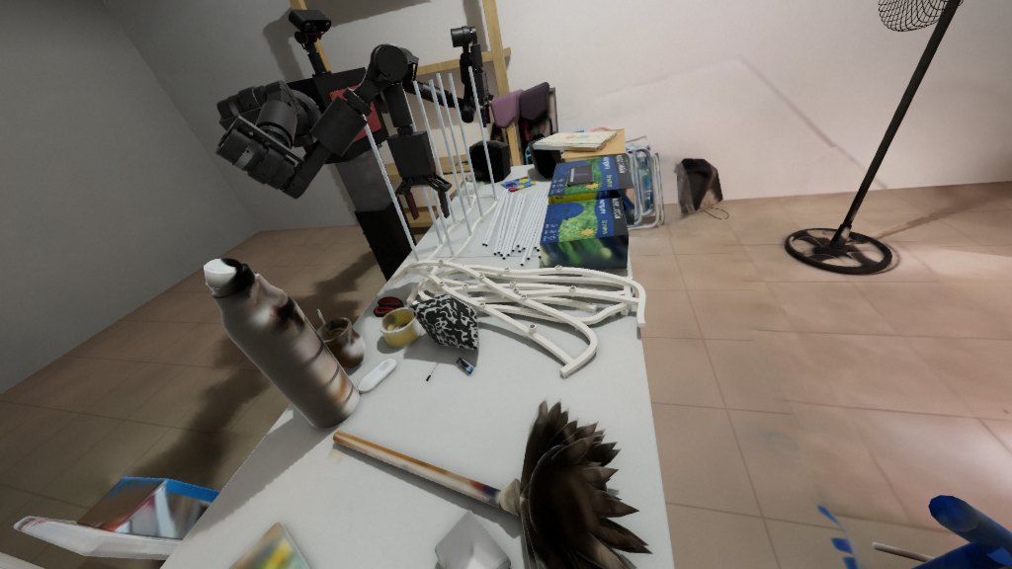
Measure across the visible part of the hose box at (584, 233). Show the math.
Real size ≈ 23.1 cm
Endpoints: (540, 236), (628, 232)
Size in pixels = √((628 - 540)² + (236 - 232)²) = 88 px
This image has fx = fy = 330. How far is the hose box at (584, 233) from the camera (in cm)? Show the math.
Distance = focal length · real size / size in pixels = 330 · 23.1 / 88 = 86.6 cm
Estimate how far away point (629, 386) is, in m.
0.614
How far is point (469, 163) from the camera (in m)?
1.183
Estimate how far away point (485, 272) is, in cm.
98.2
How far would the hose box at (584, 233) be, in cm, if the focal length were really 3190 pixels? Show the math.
Distance = focal length · real size / size in pixels = 3190 · 23.1 / 88 = 837.4 cm
